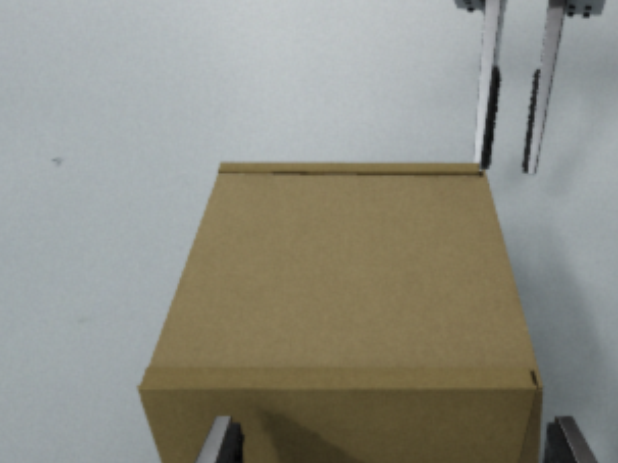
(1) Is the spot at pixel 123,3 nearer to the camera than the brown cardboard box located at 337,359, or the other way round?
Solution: brown cardboard box located at 337,359
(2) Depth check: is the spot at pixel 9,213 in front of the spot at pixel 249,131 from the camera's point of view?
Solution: yes
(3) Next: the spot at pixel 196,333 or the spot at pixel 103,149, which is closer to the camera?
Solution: spot at pixel 196,333
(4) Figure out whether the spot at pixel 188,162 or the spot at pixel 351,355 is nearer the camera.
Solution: spot at pixel 351,355
